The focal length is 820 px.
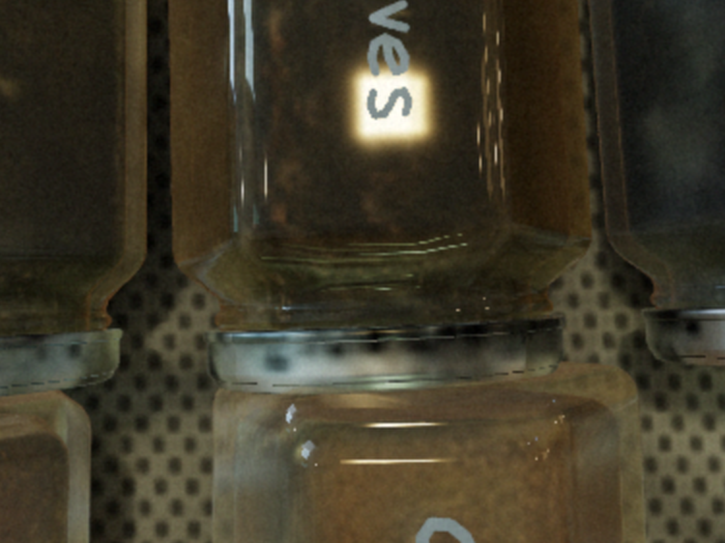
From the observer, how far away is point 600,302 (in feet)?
0.596

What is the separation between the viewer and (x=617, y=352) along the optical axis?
181 millimetres

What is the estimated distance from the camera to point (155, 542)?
0.188 meters

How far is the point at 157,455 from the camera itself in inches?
7.41

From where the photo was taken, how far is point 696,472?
0.178 metres

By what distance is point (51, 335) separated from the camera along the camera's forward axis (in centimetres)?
14.0

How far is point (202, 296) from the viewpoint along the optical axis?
0.189m

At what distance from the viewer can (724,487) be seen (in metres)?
0.178
